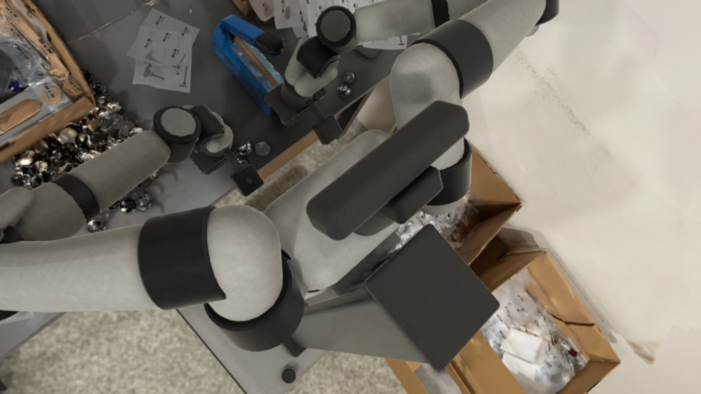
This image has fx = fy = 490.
Estimate how far from the lens the blue bag heat sealer @ 228,35 is. Report lengths in m. Answer: 0.997
What's the depth to pixel 348,192, in m? Answer: 0.406
Next, the distance between the brown cardboard box @ 558,290 and pixel 77,351. Report lengths in m. Answer: 1.506
Say which is nearer to the lens: pixel 580,350 or pixel 322,82. Answer: pixel 322,82
depth from camera for the brown cardboard box @ 558,290
Report lengths in m. Answer: 1.559
distance the blue bag heat sealer @ 228,35 and pixel 417,5
Report lengths in m. Answer: 0.436
camera-to-pixel 11,356 minus camera-to-pixel 272,281, in m? Answer: 0.992
What's the as-the-crow-flies distance from pixel 11,356 to pixel 348,192, in m? Answer: 1.524
